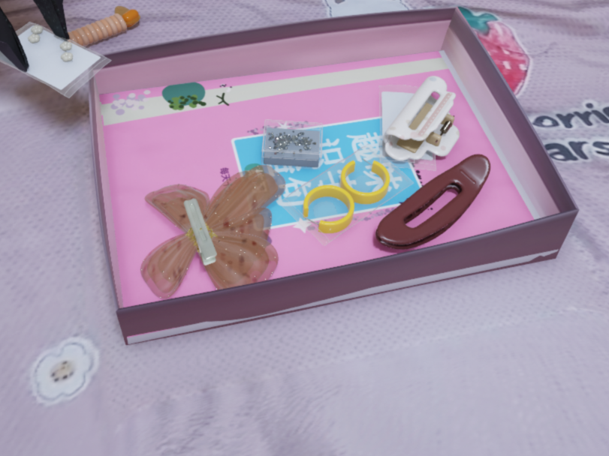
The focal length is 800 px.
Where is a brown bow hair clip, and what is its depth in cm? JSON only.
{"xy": [232, 259], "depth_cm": 52.8}
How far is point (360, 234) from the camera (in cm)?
57.0
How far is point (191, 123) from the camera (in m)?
0.634
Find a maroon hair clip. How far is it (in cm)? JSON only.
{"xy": [401, 238], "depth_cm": 54.9}
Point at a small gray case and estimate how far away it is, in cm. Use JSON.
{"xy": [296, 140], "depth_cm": 60.5}
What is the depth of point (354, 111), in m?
0.659
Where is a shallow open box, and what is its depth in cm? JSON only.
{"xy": [265, 296], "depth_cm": 50.6}
